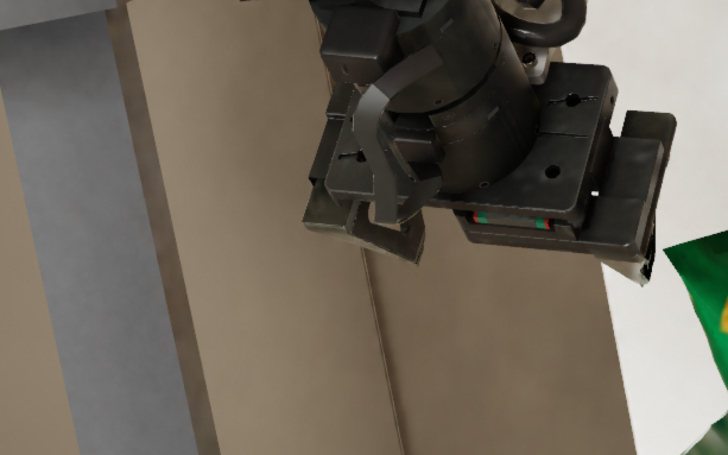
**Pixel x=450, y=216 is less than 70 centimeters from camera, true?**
no

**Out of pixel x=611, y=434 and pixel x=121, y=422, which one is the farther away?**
pixel x=611, y=434

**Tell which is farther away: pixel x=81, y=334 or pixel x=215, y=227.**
pixel x=215, y=227

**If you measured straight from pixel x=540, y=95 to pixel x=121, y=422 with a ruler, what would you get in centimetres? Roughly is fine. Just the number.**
26

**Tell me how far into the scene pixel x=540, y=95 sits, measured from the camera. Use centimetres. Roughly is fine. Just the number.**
103

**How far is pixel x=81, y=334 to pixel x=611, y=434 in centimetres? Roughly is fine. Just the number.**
52

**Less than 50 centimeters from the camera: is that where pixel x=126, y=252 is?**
no

